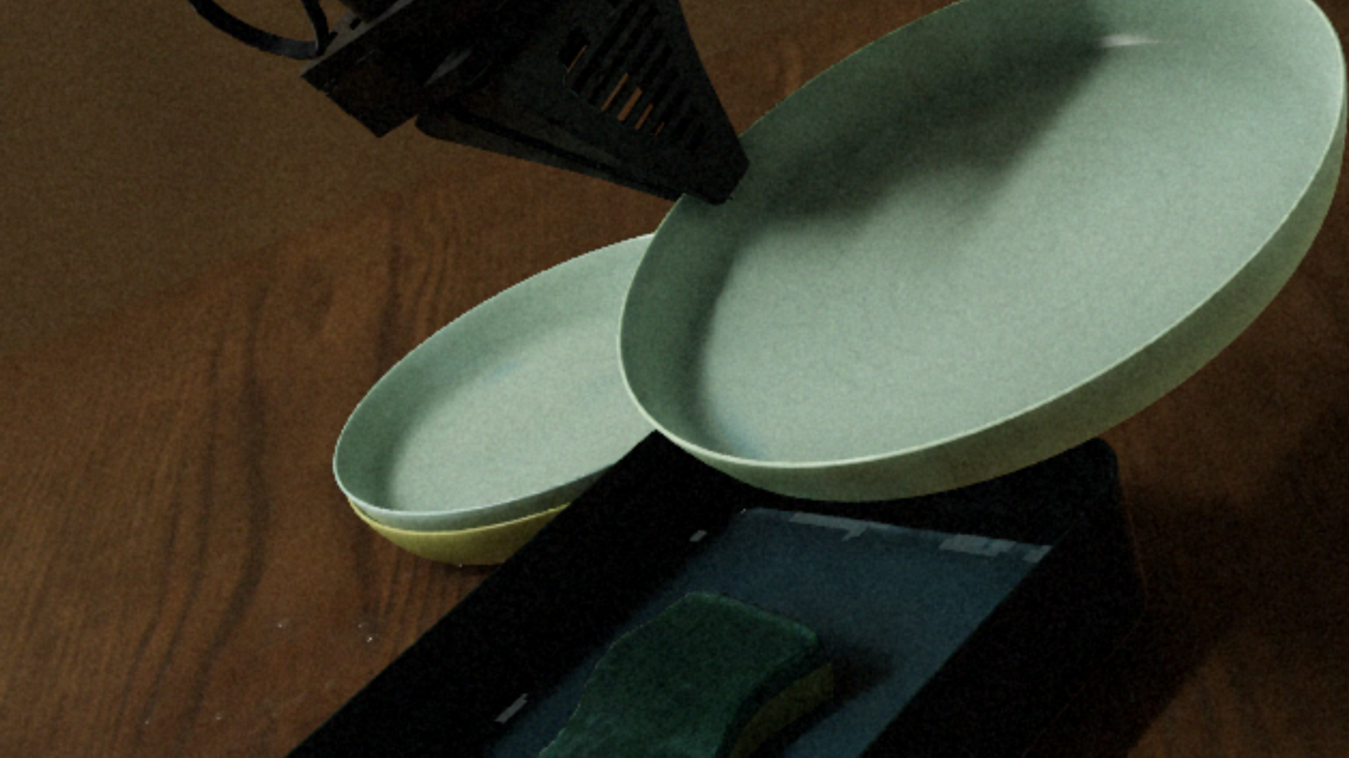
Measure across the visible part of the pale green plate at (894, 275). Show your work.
Physical span ≈ 18.3 cm
Opposite edges: (640, 410), (1344, 58)
Span in the image = √((1344 − 640)² + (410 − 58)²) = 787 px
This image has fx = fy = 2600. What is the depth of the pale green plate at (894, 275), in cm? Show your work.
Depth = focal length × physical span / span in the image = 2600 × 18.3 / 787 = 60.5 cm
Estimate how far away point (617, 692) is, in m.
0.713
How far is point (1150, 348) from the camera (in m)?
0.529
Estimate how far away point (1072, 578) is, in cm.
66.5
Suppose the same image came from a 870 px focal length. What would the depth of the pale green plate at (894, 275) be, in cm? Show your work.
Depth = focal length × physical span / span in the image = 870 × 18.3 / 787 = 20.2 cm
